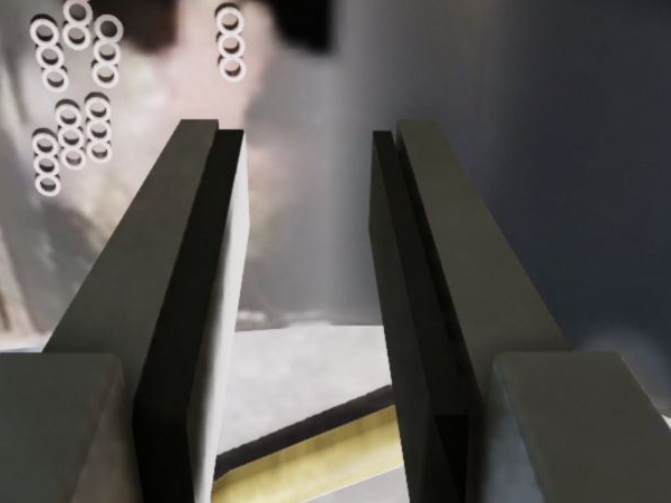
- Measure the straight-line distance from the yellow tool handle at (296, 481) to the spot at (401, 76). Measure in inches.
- 3.7 inches.
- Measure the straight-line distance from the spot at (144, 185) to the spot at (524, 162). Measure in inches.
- 2.4 inches.
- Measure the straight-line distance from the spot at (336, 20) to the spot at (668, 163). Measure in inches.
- 1.9 inches.
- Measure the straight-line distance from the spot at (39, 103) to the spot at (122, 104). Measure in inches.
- 0.5 inches.
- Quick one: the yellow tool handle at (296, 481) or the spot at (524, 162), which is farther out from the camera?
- The yellow tool handle at (296, 481).
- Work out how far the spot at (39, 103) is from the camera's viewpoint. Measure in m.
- 0.110 metres.
